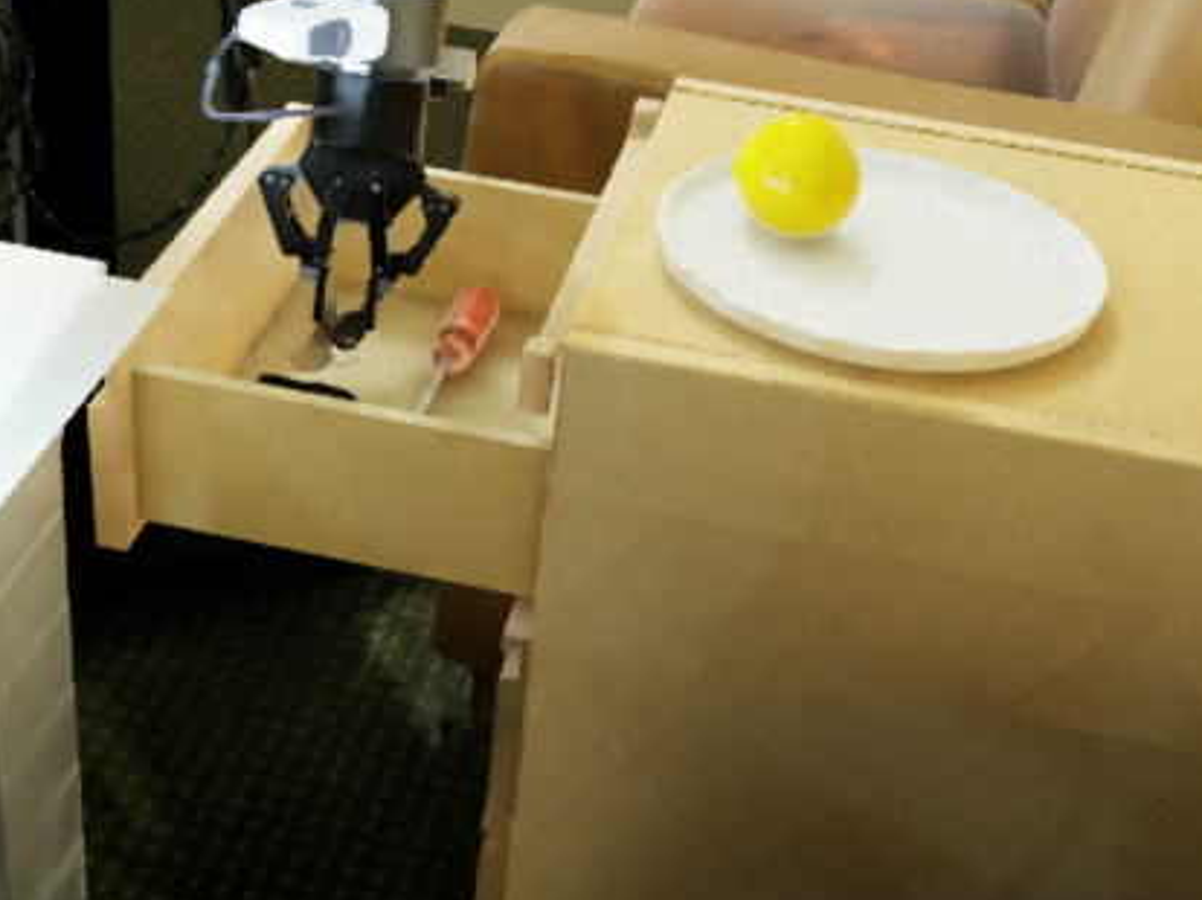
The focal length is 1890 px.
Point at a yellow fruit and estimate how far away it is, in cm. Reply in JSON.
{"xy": [808, 193], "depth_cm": 110.3}
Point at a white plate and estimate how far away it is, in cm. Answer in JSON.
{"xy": [930, 309], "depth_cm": 108.7}
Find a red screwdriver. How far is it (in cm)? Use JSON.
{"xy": [477, 306], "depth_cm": 137.4}
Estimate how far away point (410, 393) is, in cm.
132.9
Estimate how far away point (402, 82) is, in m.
1.21
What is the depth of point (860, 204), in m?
1.19
